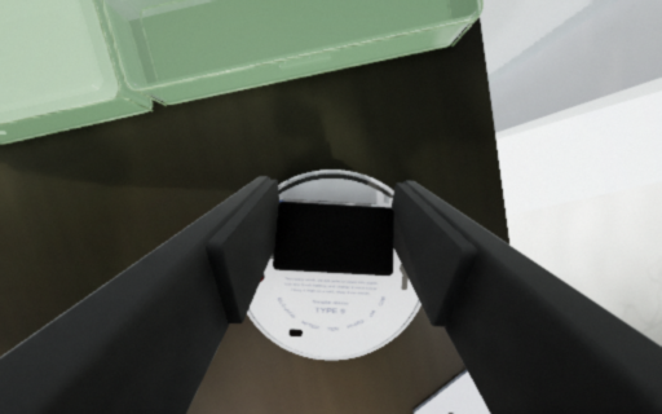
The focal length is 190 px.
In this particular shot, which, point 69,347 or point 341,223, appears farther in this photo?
point 341,223

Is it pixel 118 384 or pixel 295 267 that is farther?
pixel 295 267

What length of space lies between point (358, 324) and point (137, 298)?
0.098 m

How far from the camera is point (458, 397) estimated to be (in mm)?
140

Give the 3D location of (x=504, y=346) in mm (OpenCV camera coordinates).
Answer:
(27, 22, 30)

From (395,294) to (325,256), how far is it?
0.171 feet

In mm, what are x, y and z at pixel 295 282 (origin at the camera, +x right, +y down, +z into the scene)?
(-18, 38, 97)

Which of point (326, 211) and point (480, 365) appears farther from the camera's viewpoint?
point (326, 211)

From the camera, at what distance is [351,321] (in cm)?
9.9

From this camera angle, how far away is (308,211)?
0.071 metres

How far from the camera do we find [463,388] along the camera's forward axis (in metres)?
0.139

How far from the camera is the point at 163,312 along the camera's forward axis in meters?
0.026

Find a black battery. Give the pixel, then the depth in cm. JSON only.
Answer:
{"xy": [354, 249], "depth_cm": 7.0}

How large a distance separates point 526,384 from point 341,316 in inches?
3.22

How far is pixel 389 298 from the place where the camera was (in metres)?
0.098

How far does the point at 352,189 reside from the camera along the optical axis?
0.093m

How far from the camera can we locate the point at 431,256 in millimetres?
46
